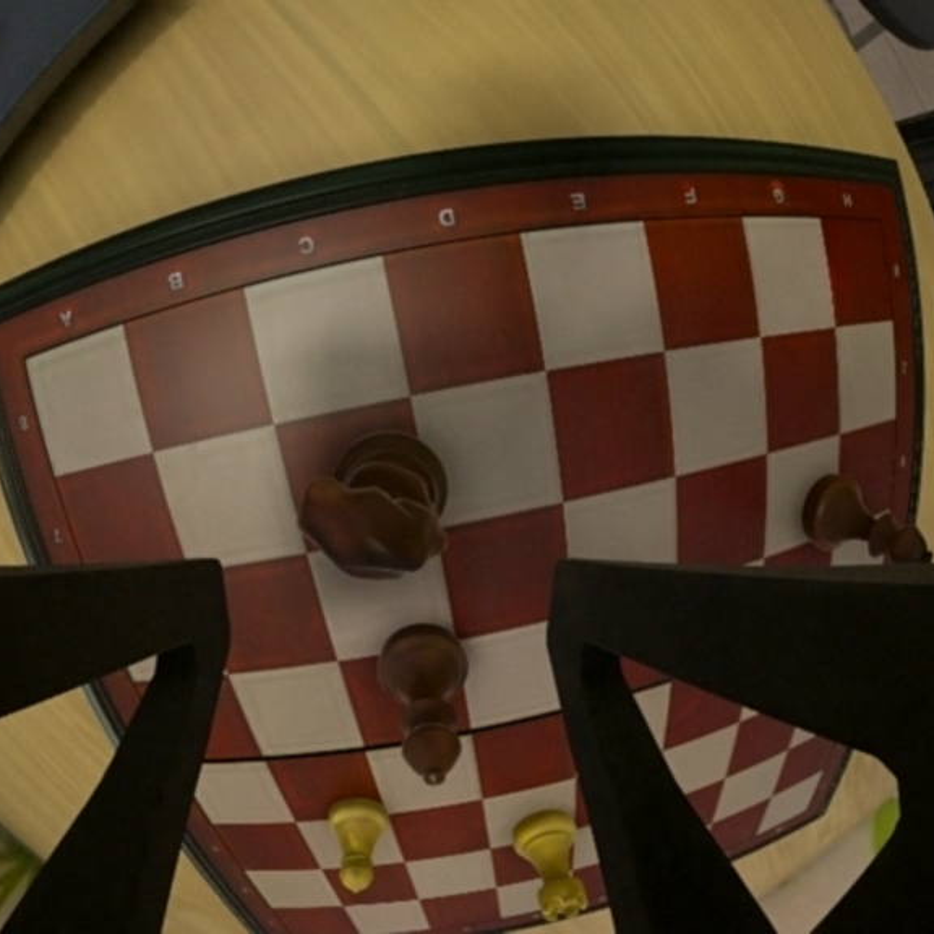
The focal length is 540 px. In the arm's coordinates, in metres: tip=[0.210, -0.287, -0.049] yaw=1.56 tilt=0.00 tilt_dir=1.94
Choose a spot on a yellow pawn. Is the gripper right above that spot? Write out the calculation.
Yellow pawn: pixel (352, 824)
Going straight down, the gripper lands at: (388, 563)
Offset right in the image ≈ -0.013 m
Offset up in the image ≈ -0.117 m
Image right, in the arm's axes = (cos(yaw), sin(yaw)) = (cos(1.56), sin(1.56)) = (0.011, 1.000)
Image up, in the arm's axes = (-sin(yaw), cos(yaw)) = (-1.000, 0.011)
Move = offset right × image right + offset up × image up = -0.013 × (0.011, 1.000) + (-0.117) × (-1.000, 0.011) = (0.117, -0.014) m
Goal = tip + move = (0.210, -0.287) + (0.117, -0.014) = (0.327, -0.301) m
Length of the move = √(0.117² + (-0.014)²) = 0.118 m
Lined up (within 0.02 m)? 0.118 ≥ 0.02, so no
